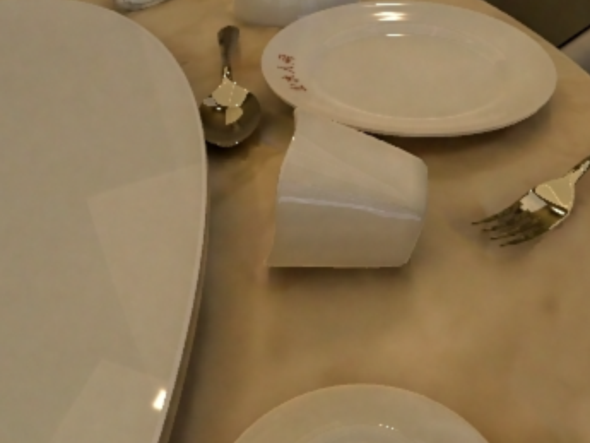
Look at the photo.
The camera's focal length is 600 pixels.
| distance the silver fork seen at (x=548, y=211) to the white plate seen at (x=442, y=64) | 16 cm |
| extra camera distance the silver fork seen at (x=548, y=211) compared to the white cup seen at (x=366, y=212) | 5 cm |
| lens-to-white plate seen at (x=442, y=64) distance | 42 cm |
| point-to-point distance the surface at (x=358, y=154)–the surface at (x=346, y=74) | 17 cm |
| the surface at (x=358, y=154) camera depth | 26 cm |
